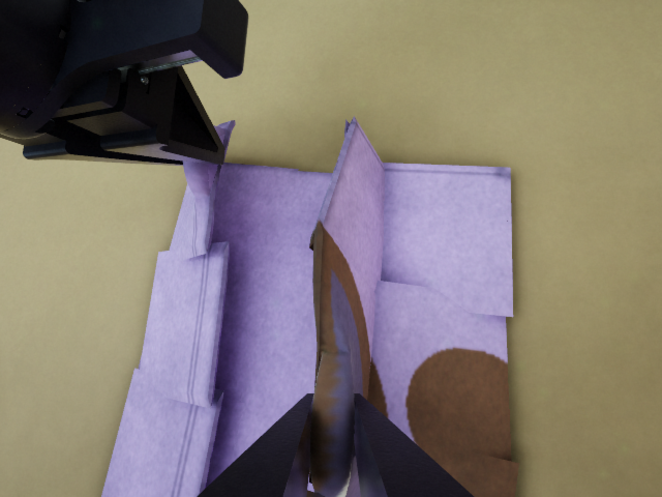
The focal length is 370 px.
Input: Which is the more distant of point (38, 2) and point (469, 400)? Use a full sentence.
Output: When point (38, 2) and point (469, 400) are compared by camera distance, the farther is point (469, 400).
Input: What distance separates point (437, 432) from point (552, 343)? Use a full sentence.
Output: The actual distance between point (437, 432) and point (552, 343) is close to 8.3 cm.
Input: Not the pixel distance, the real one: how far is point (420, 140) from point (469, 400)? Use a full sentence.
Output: Measured point to point, point (420, 140) and point (469, 400) are 16.6 cm apart.
